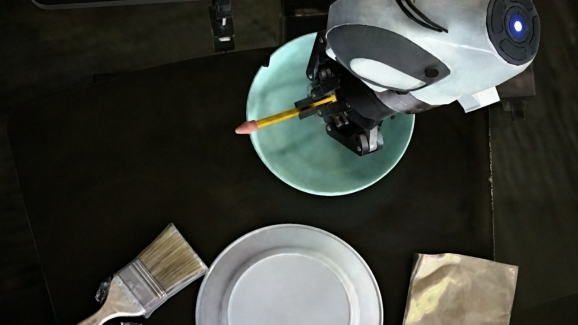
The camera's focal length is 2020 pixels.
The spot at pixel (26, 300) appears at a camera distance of 2.8 metres.
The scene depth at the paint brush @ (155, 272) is 2.0 metres.
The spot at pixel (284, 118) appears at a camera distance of 2.0 metres.
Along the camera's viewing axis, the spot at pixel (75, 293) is 2.1 metres out.
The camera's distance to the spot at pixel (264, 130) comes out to 2.1 metres.
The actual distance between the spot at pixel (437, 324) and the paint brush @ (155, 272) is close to 0.3 metres.
